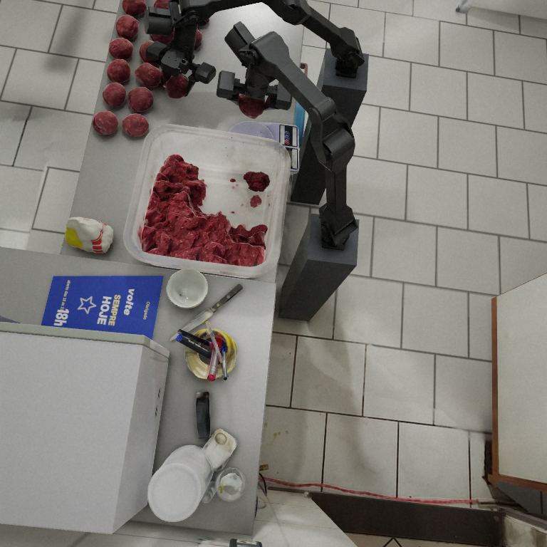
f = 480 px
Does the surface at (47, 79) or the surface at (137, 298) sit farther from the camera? surface at (47, 79)
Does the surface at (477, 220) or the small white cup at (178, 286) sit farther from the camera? surface at (477, 220)
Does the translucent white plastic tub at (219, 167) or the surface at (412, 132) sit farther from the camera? surface at (412, 132)
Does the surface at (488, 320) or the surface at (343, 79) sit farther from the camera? surface at (488, 320)
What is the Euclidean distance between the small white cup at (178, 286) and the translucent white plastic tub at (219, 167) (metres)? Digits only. 0.38
